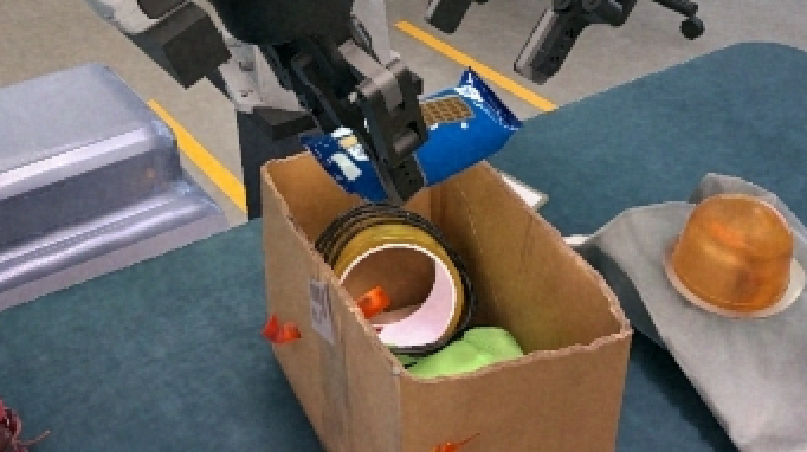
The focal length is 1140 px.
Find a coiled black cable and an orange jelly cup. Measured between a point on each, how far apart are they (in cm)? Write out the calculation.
Coiled black cable: pixel (427, 228), depth ≈ 75.1 cm
Orange jelly cup: pixel (751, 278), depth ≈ 73.0 cm
Offset in the image plane ≈ 20.8 cm
Depth offset = 75.1 − 73.0 = 2.1 cm
Distance = √(offset in the image plane² + depth offset²) = √(20.8² + 2.1²) = 20.9 cm
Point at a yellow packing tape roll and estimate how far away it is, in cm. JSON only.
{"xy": [443, 325], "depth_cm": 75.3}
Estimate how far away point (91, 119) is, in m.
1.093
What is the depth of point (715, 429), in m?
0.719
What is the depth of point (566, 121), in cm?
108.2
